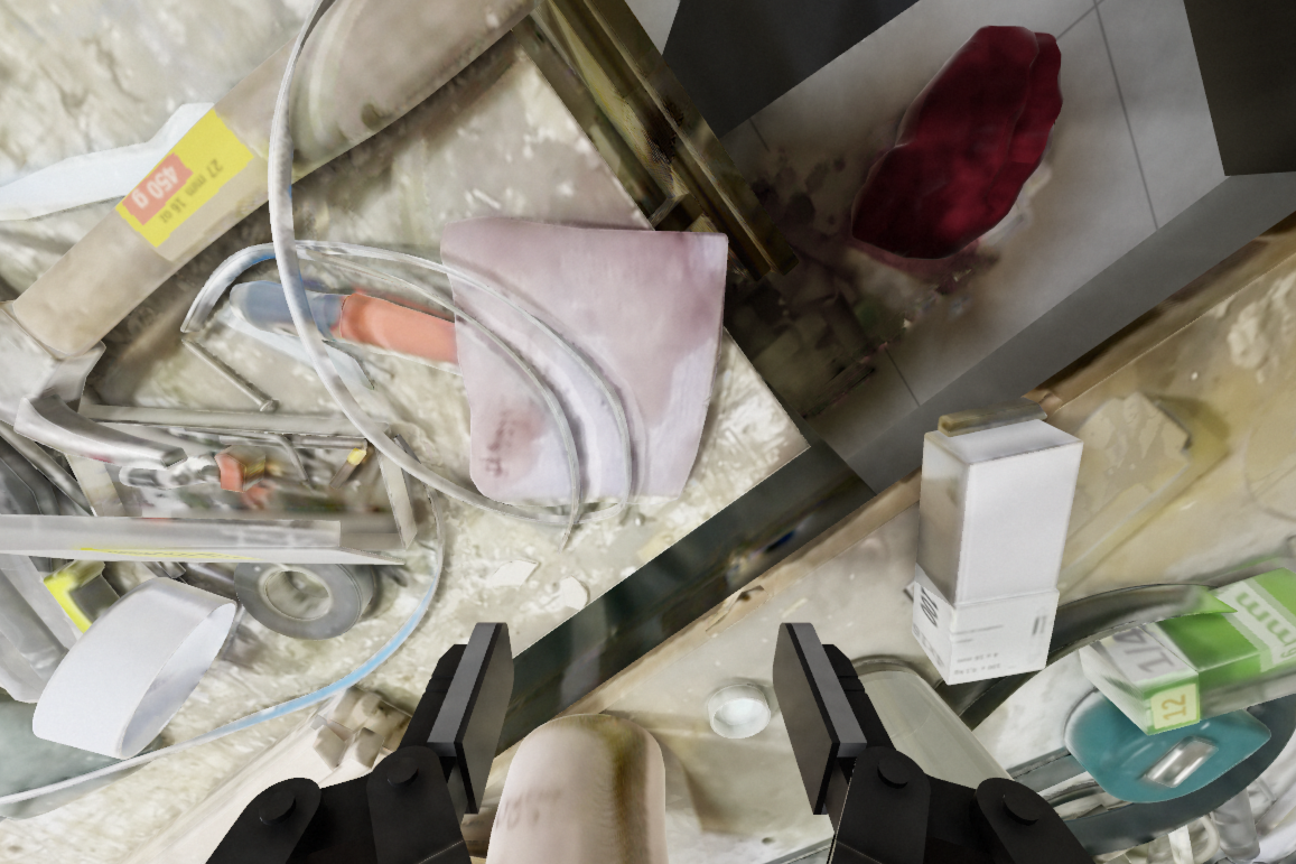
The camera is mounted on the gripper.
Operator: The crimson bag near (990, 141): how wide? Use a full sentence.
Robot: Edge to edge, the crimson bag near (990, 141) spans 0.216 meters.
Operator: How long is the small white carton near (988, 622)? Use a full sentence.
Robot: At full length, the small white carton near (988, 622) measures close to 0.111 meters.
Operator: i need the depth for the crimson bag near (990, 141)
Use a full sentence.
Robot: Measured from the camera, the crimson bag near (990, 141) is 0.761 meters away.
Operator: What's the straight distance from the pink cloth near (662, 331) over to the small white carton near (988, 622)? Use a full sentence.
Robot: Measured point to point, the pink cloth near (662, 331) and the small white carton near (988, 622) are 0.174 meters apart.
